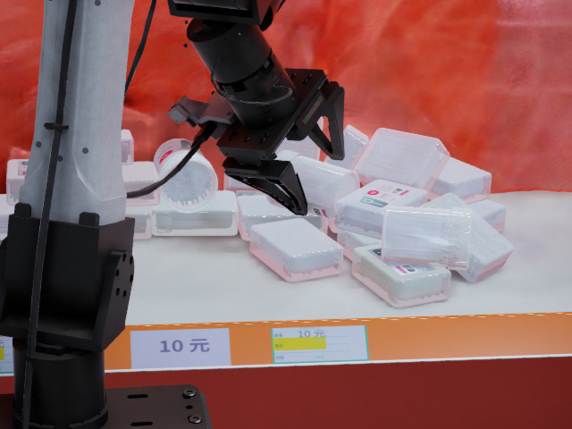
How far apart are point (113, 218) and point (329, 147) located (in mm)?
428

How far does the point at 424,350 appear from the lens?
122.0cm

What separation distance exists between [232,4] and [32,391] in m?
0.380

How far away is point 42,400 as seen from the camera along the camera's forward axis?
1015 mm

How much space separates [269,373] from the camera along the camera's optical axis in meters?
1.562

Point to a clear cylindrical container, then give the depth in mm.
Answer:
(424, 243), 1277 mm

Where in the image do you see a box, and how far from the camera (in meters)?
(300, 252), 1.318 meters

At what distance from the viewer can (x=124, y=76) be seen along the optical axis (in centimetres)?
102.6

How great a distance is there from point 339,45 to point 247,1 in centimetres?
24.2

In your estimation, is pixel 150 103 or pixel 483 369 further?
pixel 483 369

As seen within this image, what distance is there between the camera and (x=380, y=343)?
121.7 centimetres

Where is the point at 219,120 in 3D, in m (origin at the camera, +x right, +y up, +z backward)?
(-0.060, 0.085, -1.355)

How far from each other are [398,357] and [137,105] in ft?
1.323

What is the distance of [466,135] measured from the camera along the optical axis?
1.502m

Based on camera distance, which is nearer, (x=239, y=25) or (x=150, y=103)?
(x=239, y=25)

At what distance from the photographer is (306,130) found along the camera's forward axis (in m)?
1.328

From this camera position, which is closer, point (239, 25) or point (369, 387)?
point (239, 25)

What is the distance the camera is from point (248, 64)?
128.0 centimetres

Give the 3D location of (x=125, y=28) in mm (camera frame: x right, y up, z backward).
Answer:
(-108, 125, -1015)
